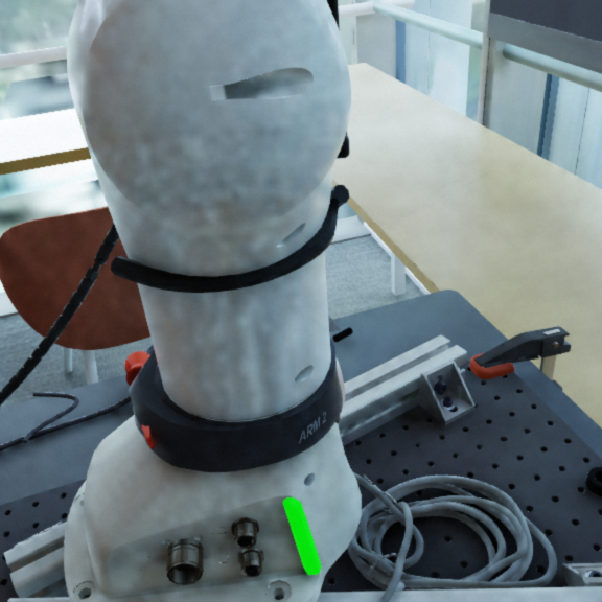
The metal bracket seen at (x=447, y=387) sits 65.8 cm from the camera.
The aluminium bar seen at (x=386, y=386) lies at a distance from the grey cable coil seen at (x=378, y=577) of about 19.4 cm.
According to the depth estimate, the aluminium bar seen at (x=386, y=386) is 62.3 cm from the camera.
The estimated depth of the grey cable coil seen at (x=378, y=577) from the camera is 47.5 cm.
